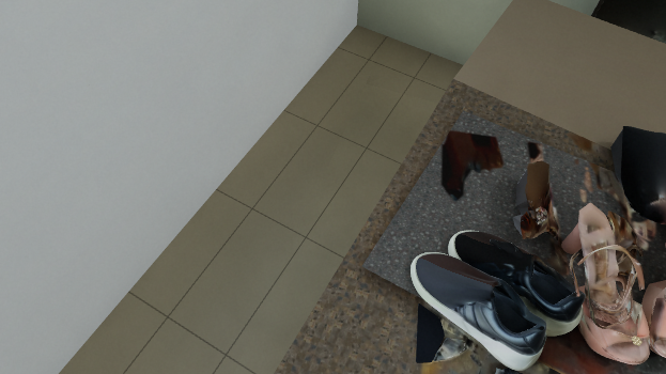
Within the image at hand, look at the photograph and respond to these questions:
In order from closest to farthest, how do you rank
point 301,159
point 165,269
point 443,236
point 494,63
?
point 443,236, point 494,63, point 165,269, point 301,159

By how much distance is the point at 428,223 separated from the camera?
986 mm

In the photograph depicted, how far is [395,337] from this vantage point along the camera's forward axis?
0.883 metres

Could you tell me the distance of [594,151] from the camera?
113.5 centimetres

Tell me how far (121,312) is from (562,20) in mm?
2075

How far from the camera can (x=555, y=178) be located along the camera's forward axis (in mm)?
1054

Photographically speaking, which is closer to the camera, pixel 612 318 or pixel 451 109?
pixel 612 318

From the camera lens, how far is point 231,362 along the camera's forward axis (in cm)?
192.3

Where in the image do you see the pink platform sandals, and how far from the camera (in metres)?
[603,320], 0.808 metres

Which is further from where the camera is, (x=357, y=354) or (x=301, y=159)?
(x=301, y=159)

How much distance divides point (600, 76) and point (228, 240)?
1.685 m

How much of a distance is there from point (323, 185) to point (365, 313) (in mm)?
1529

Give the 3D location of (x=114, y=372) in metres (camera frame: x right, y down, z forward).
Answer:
(-0.909, 0.773, 1.897)

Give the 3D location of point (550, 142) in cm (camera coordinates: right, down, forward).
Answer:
(54.9, -11.2, 114.8)

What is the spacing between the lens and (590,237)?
0.855 metres

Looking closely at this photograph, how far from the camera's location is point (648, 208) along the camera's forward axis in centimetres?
95.4

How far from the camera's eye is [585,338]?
84.4cm

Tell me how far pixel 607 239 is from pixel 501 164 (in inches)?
11.58
